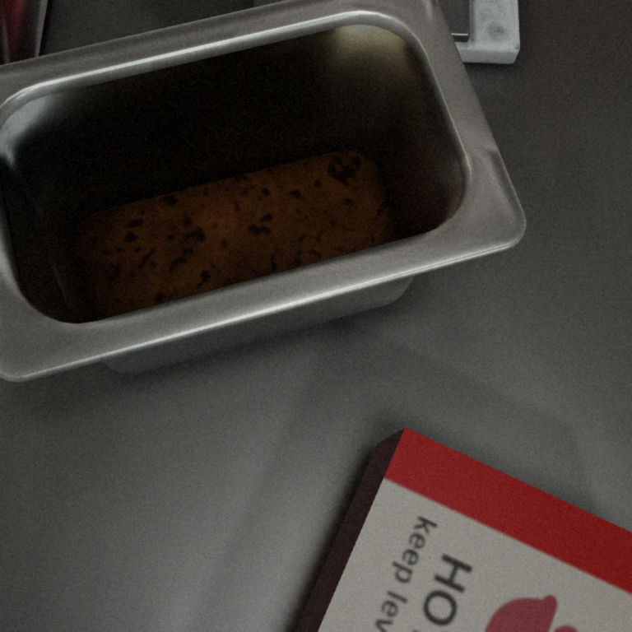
<question>Distance of the spot at pixel x=114, y=480 from the lens?</question>
<answer>approx. 34.3 centimetres</answer>
<question>From this vantage point, how far off is the spot at pixel x=63, y=152?</question>
<answer>approx. 31.7 centimetres</answer>
<question>Guess how far the spot at pixel x=211, y=156 is from the lens.</question>
<answer>approx. 34.8 centimetres</answer>
<question>Work out how far the spot at pixel x=231, y=424 is from the spot at pixel x=377, y=389.</question>
<answer>approx. 6.4 centimetres</answer>
